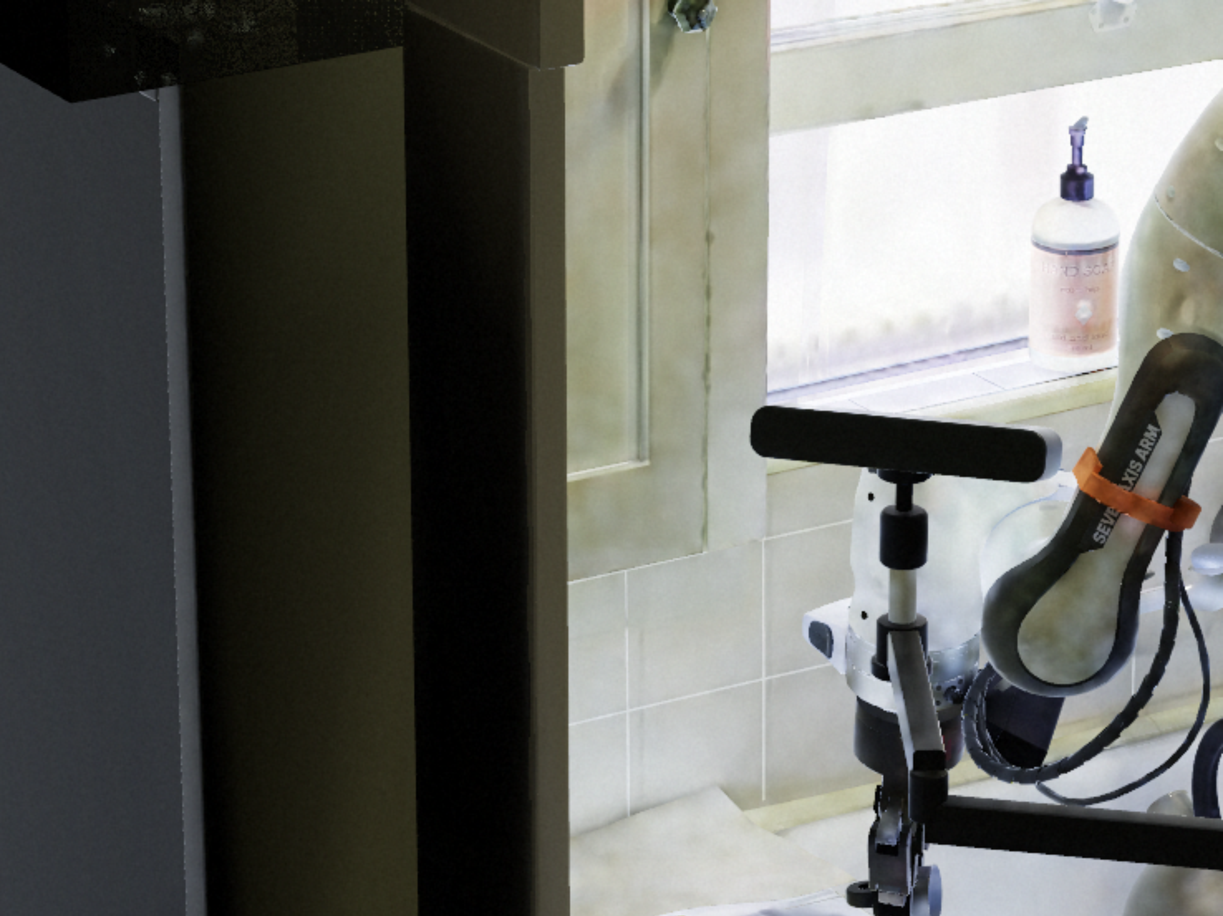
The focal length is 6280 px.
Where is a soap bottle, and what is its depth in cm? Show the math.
Pixel: (1064, 289)
Opposite edges: (1071, 372), (1076, 202)
Size in the image = √((1076 - 1071)² + (372 - 202)²) = 170 px
True size ≈ 12.7 cm
Depth = focal length · true size / size in the image = 6280 · 12.7 / 170 = 469.2 cm
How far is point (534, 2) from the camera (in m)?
2.397
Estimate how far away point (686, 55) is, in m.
4.004
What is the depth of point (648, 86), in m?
4.000
